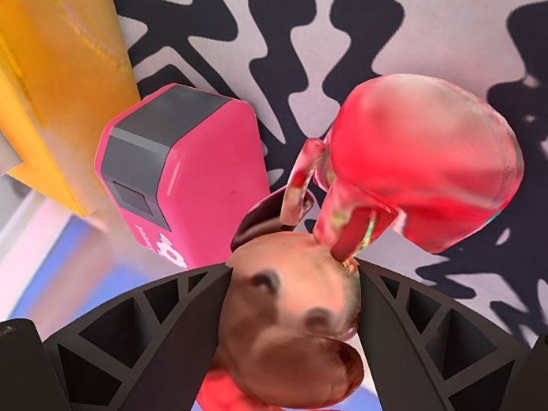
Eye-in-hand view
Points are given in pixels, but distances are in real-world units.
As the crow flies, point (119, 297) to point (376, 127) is seven centimetres.
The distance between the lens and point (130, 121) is seventeen centimetres.
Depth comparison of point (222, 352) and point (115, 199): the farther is point (115, 199).
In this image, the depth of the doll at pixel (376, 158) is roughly nine centimetres.
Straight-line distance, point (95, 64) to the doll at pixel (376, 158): sixteen centimetres.
